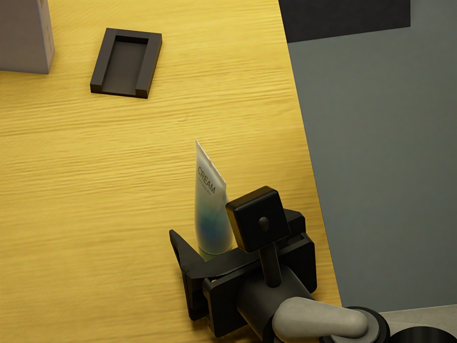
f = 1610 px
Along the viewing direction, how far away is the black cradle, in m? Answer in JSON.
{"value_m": 1.61}
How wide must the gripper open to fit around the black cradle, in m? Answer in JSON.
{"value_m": 0.06}
